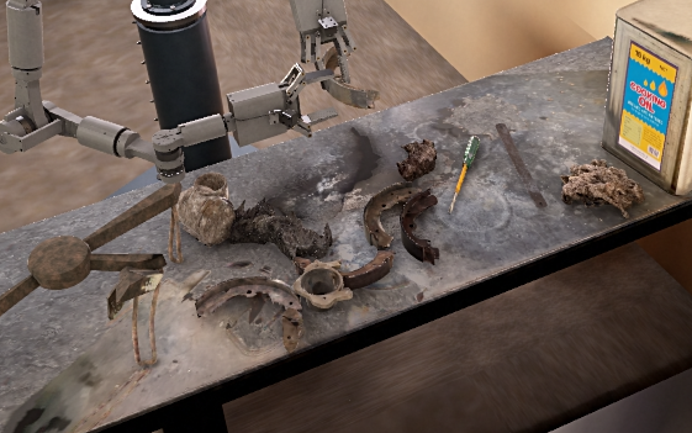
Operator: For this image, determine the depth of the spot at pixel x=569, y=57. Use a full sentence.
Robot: In camera coordinates, the spot at pixel x=569, y=57 has a depth of 2.63m.
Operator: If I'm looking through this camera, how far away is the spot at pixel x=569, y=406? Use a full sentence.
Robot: From the viewpoint of this photo, the spot at pixel x=569, y=406 is 2.47m away.
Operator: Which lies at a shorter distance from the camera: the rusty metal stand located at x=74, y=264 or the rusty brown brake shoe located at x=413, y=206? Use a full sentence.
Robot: Weighing the rusty metal stand located at x=74, y=264 against the rusty brown brake shoe located at x=413, y=206 for camera distance, the nearer is the rusty metal stand.
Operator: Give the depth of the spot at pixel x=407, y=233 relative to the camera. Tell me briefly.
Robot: The spot at pixel x=407, y=233 is at a depth of 2.14m.
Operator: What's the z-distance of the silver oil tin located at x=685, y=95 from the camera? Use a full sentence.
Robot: Looking through the camera, the silver oil tin located at x=685, y=95 is about 2.06m away.
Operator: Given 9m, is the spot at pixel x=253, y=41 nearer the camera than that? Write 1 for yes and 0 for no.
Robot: 1
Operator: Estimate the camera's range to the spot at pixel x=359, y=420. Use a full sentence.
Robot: As far as I can tell, the spot at pixel x=359, y=420 is 2.49m from the camera.
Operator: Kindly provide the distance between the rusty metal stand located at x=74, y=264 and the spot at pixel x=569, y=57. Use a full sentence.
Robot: The distance of the rusty metal stand located at x=74, y=264 from the spot at pixel x=569, y=57 is about 1.36m.
